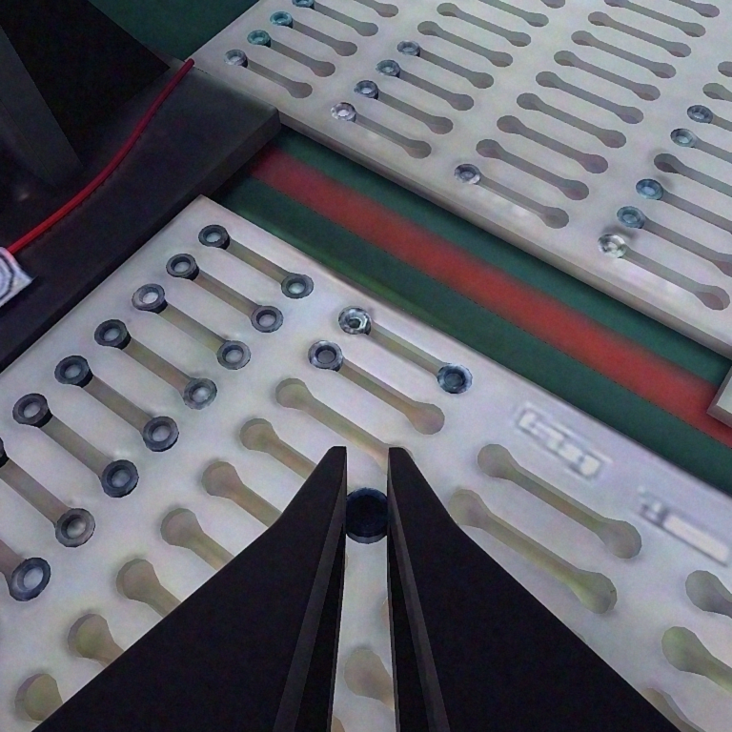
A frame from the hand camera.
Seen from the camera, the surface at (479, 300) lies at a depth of 201mm.
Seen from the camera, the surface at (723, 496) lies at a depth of 154mm.
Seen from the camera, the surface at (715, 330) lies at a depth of 187mm.
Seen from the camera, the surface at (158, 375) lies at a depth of 177mm.
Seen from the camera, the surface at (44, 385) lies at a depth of 171mm.
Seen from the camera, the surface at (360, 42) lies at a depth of 254mm.
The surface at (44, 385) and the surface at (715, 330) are 209mm apart.
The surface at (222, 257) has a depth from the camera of 193mm.
